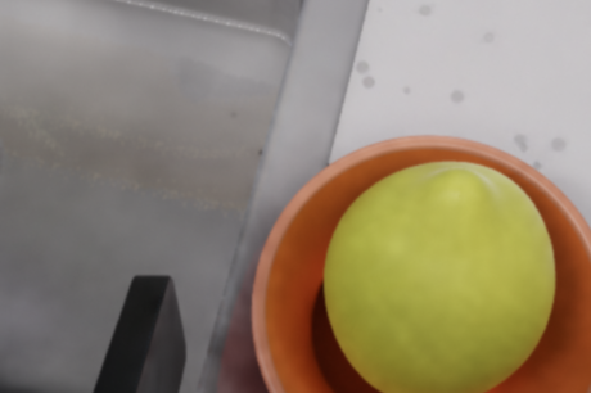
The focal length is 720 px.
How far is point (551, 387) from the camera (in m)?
0.123
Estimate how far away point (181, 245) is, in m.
0.225
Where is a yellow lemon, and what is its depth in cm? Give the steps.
Location: (478, 279)
Edges: (323, 283), (554, 283)
Apparent span = 554 − 323 = 231 px
Real span ≈ 3.5 cm
Depth = focal length × real span ÷ apparent span = 720 × 3.5 ÷ 231 = 10.9 cm
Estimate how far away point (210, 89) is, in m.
0.238
